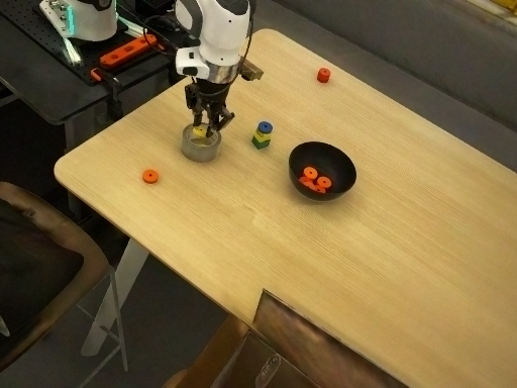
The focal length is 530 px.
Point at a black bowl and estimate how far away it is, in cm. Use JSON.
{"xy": [302, 157], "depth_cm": 134.3}
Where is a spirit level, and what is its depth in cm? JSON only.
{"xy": [116, 55], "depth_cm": 142.8}
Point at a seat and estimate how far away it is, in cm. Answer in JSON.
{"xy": [32, 332], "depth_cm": 119.2}
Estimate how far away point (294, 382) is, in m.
1.047
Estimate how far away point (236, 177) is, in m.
1.288
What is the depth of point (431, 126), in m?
1.589
